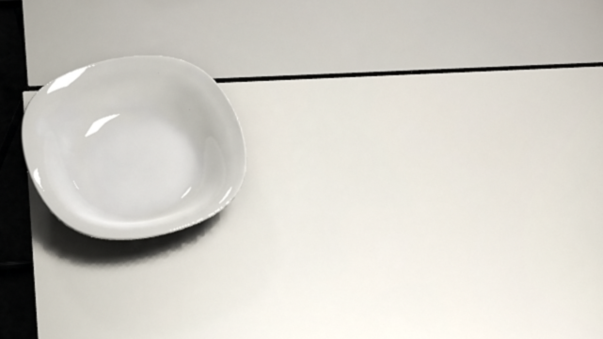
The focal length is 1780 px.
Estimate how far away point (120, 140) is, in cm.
176.8
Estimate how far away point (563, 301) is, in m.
1.713
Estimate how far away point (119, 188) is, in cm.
173.6
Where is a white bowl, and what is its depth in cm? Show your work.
Location: (155, 173)
Endpoints: (29, 173), (238, 121)
Apparent span = √((238 − 29)² + (173 − 121)²) = 215 px
Actual span ≈ 21.2 cm
Distance = focal length × actual span ÷ apparent span = 1780 × 21.2 ÷ 215 = 175.5 cm
